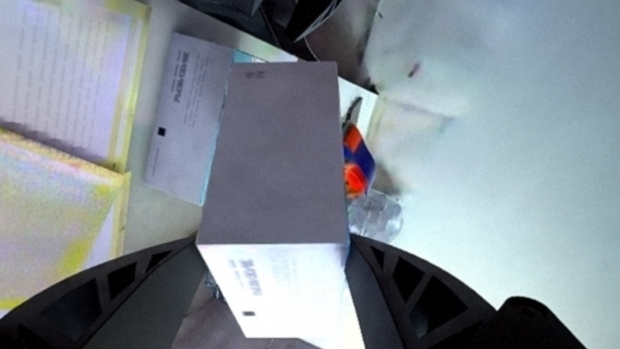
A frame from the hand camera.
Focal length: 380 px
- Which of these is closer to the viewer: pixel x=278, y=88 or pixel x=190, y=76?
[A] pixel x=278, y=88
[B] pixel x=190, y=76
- A
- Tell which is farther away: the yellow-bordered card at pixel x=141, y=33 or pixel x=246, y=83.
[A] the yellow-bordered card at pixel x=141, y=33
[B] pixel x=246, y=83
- A
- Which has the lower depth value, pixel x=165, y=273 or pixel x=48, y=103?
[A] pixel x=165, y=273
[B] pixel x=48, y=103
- A
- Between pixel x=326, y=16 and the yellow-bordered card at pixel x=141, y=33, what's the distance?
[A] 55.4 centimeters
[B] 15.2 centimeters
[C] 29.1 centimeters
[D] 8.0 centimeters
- B
